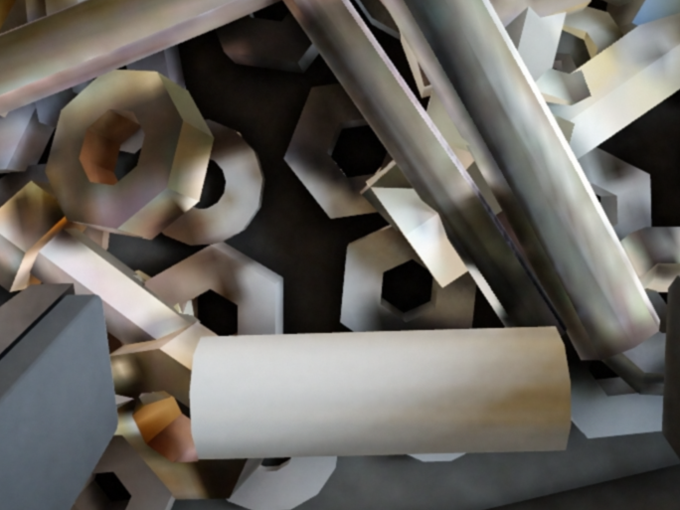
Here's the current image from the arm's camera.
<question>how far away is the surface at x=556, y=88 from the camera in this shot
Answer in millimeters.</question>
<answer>92 millimeters</answer>
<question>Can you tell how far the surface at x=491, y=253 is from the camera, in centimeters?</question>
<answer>8.8 centimeters</answer>
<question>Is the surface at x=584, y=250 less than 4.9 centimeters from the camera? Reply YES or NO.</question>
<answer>NO</answer>
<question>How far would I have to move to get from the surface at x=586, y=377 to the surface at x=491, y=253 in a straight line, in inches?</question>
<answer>0.9 inches</answer>
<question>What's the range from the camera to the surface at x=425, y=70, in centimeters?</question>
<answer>8.8 centimeters</answer>
